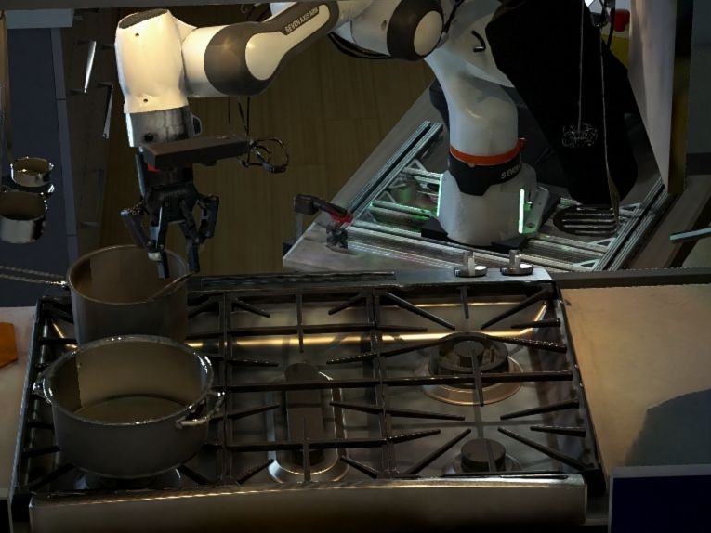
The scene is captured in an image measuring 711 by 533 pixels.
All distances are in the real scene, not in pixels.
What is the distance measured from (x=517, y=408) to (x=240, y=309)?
452 mm

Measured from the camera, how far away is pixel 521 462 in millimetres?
3306

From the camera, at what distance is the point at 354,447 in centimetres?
322.6

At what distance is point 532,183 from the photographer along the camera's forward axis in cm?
407.9

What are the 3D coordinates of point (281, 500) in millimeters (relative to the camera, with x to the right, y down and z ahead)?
(-94, 296, 3069)

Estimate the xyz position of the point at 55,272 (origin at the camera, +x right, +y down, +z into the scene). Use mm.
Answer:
(-605, 12, 4890)

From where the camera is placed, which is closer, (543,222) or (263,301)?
(263,301)

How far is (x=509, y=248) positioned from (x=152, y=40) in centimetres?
96.5

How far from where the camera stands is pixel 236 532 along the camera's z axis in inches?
121.65

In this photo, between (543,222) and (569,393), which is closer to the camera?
(569,393)

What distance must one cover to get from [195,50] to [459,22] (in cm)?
59.7

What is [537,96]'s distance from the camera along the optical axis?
122.11 inches

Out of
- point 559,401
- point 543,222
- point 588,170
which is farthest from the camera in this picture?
point 543,222

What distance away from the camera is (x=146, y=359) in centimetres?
329.3

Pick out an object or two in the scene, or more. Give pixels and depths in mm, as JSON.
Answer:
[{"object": "hanging whisk", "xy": [579, 111], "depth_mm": 3103}, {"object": "hanging utensil", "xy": [559, 214], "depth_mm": 3010}, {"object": "burner inner cap", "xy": [465, 348], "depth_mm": 3477}, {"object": "steel pot", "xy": [119, 379], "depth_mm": 3305}]

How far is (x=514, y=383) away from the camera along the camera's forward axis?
11.385 ft

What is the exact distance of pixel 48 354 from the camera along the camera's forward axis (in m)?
3.505

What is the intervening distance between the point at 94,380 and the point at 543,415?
2.074ft
